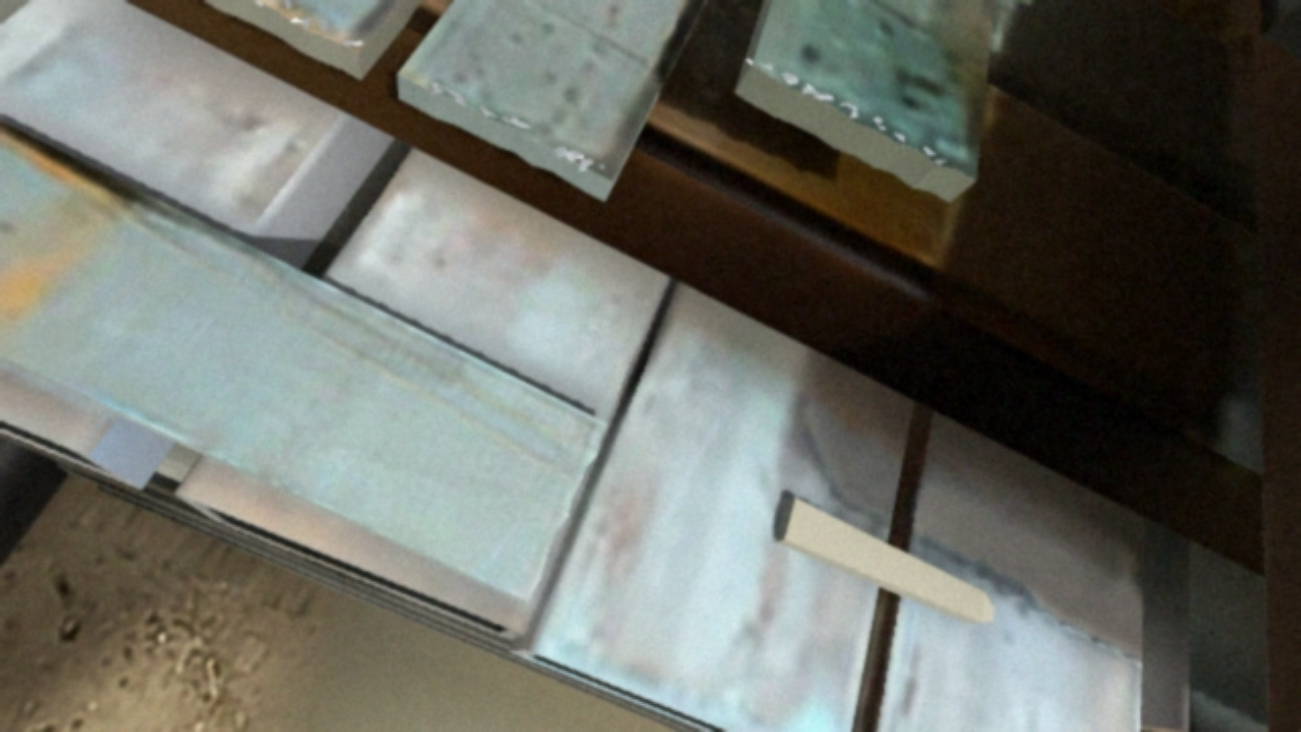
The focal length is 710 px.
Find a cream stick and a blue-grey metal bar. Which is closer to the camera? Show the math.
Cream stick: pixel (954, 600), depth ≈ 16.3 cm
Blue-grey metal bar: pixel (186, 328), depth ≈ 13.6 cm
Comparison: 13.6 < 16.3
Answer: blue-grey metal bar
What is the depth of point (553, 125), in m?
0.132
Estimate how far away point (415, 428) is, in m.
0.141
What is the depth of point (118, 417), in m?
0.137
